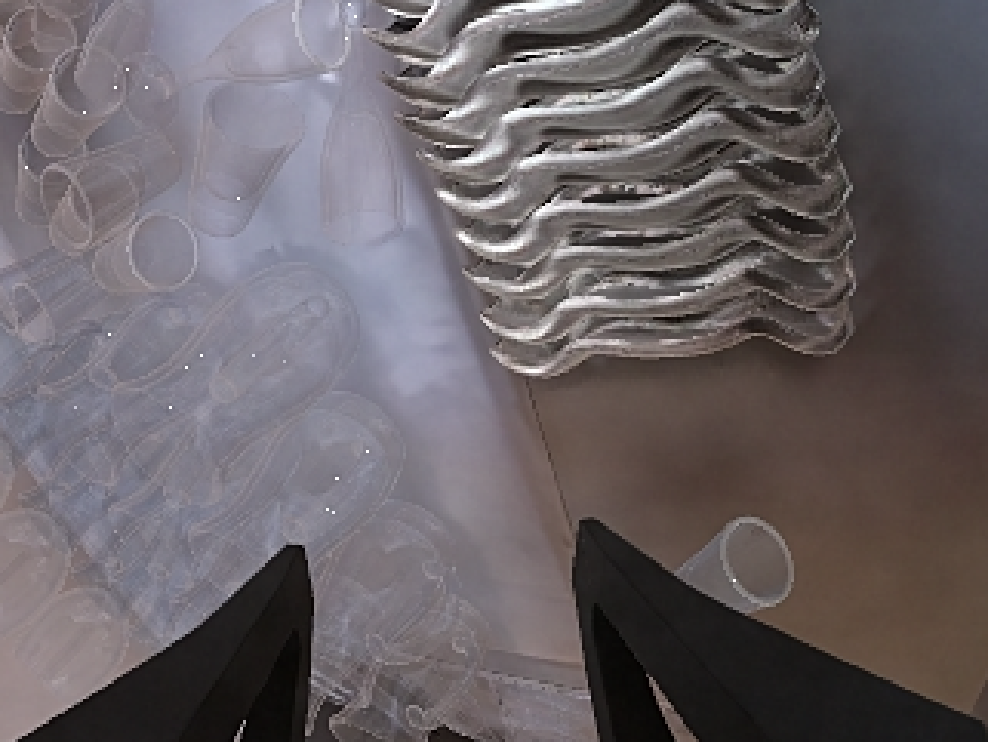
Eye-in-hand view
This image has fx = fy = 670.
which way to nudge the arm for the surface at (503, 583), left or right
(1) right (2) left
1
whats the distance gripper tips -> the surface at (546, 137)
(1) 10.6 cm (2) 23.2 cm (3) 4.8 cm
1
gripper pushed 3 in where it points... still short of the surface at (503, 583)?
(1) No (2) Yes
2
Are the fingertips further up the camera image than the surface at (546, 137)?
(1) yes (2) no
2
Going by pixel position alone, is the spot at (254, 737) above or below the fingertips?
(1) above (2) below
2
